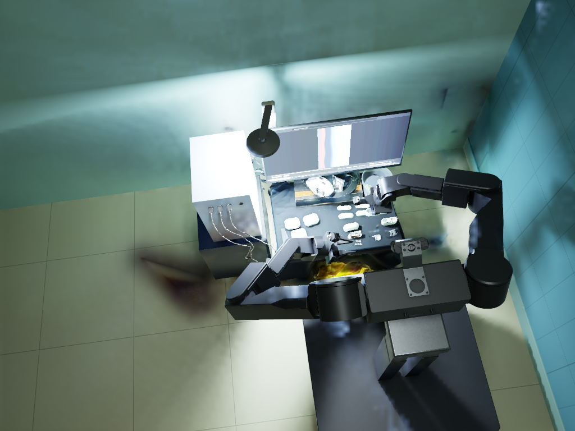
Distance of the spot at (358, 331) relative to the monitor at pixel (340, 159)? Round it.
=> 2 ft
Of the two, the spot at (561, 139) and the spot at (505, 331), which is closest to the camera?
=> the spot at (561, 139)
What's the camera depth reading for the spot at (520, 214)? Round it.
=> 7 ft
